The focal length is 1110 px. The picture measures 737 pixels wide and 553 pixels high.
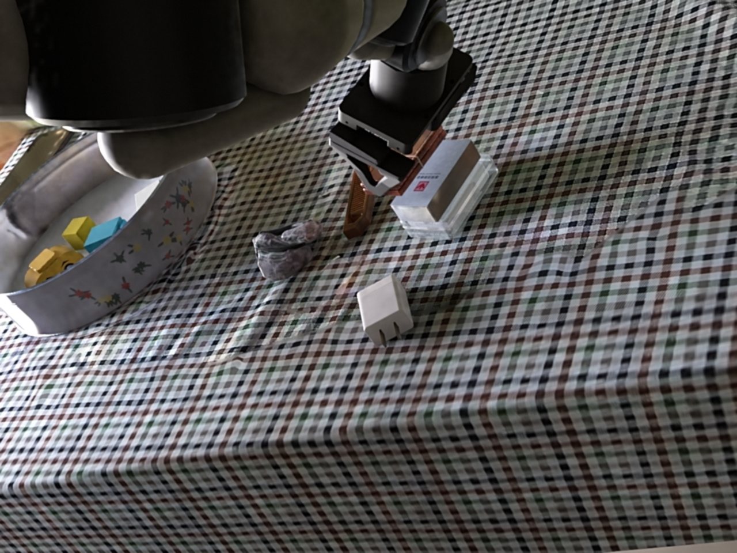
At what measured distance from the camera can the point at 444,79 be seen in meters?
0.832

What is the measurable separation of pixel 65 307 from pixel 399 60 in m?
0.528

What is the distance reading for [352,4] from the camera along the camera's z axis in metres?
0.488

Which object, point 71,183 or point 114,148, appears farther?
point 71,183

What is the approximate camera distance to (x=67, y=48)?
0.402 metres

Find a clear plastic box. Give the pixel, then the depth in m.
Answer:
(440, 228), 0.918 m

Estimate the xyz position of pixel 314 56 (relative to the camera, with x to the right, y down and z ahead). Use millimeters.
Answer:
(-23, -93, 469)

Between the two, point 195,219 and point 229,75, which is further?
point 195,219

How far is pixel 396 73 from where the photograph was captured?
0.797 m

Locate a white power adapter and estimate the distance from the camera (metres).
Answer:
(384, 296), 0.880 metres

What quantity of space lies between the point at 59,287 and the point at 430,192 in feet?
1.337

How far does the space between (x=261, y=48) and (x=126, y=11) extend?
2.99 inches

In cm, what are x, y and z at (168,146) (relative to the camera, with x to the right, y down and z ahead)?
(-8.0, -5.2, 44.2)

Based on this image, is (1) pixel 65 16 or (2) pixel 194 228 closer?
(1) pixel 65 16

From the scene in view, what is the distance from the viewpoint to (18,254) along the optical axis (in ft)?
4.224

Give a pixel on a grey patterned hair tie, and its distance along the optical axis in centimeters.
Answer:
(288, 247), 100.1 centimeters

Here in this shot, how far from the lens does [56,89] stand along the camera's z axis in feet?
1.343

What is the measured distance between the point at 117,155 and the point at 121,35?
0.058m

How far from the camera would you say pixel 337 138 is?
2.772 ft

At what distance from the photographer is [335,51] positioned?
18.84 inches
